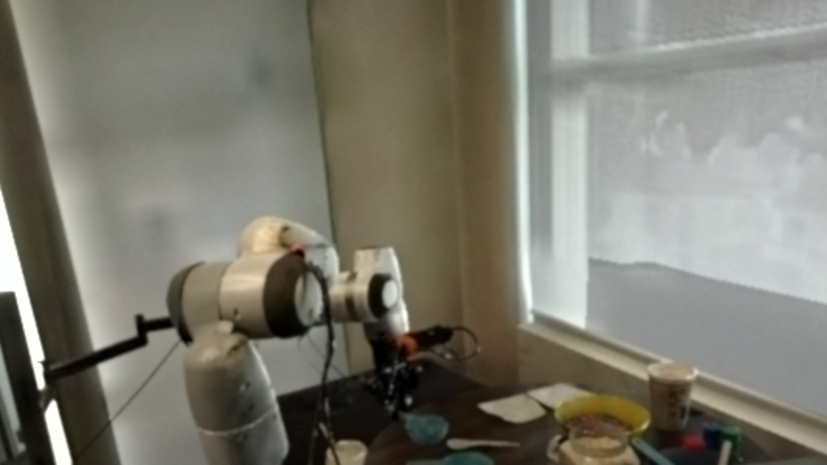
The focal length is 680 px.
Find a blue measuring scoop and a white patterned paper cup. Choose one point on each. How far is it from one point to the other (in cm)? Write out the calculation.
Blue measuring scoop: at (435, 428), depth ~ 136.3 cm
White patterned paper cup: at (674, 402), depth ~ 136.4 cm
Offset across the image ~ 48.3 cm
Depth offset = 136.4 - 136.3 = 0.1 cm
Total distance = sqrt(offset across the image**2 + depth offset**2) = sqrt(48.3**2 + 0.1**2) = 48.3 cm
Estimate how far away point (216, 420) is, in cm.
84.5
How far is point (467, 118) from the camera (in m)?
2.642
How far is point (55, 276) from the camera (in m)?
2.307
